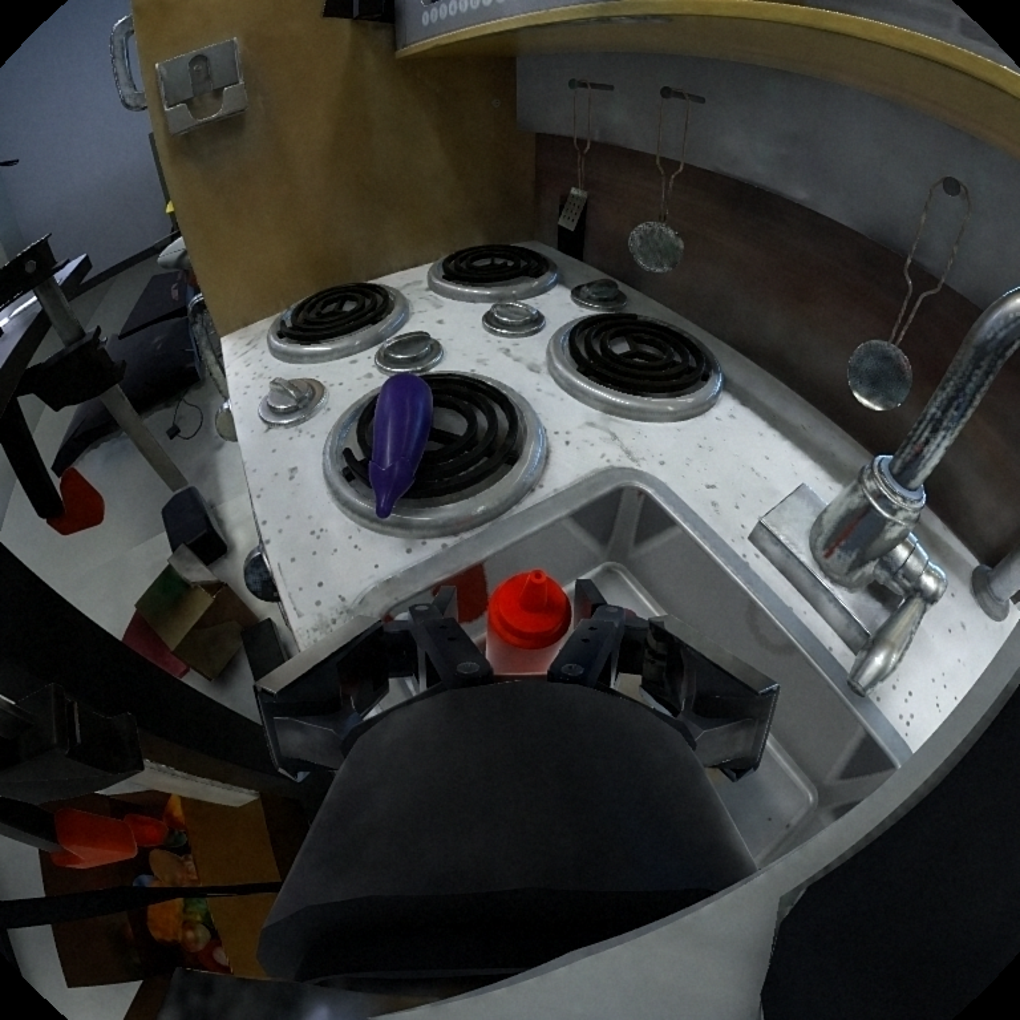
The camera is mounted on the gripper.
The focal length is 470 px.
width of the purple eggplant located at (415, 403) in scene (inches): 1.0
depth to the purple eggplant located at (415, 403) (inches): 9.0
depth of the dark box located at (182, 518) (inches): 32.9
